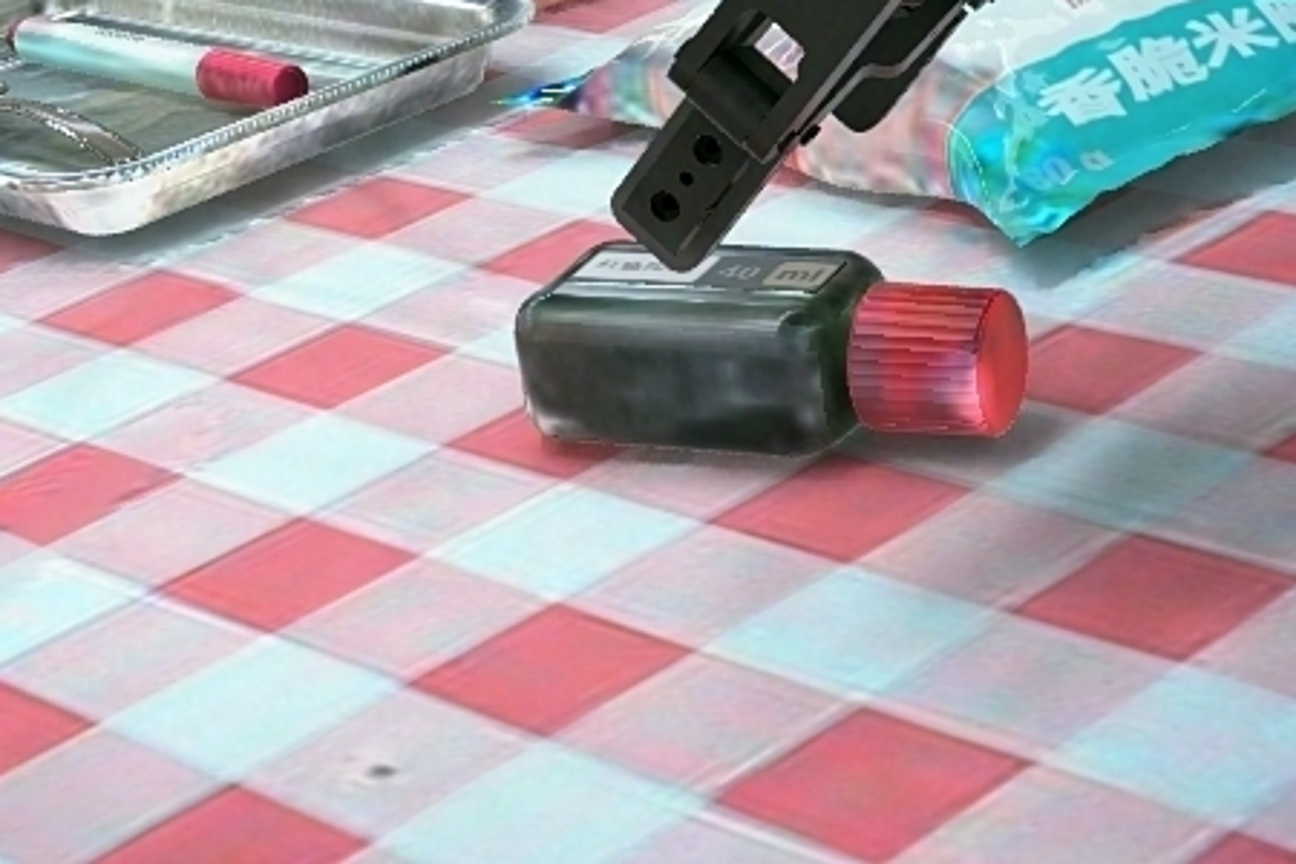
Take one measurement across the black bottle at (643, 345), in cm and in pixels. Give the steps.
Physical span: about 7.4 cm
Edge pixels: (515, 340), (846, 354)
Span in pixels = sqrt((846 - 515)^2 + (354 - 340)^2) = 331 px
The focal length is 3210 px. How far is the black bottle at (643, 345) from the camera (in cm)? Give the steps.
Depth = focal length * physical span / span in pixels = 3210 * 7.4 / 331 = 71.8 cm
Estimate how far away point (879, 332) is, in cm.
67.1
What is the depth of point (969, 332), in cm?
66.3
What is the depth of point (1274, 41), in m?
0.837
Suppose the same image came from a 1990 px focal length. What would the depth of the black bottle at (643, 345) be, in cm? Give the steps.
Depth = focal length * physical span / span in pixels = 1990 * 7.4 / 331 = 44.5 cm
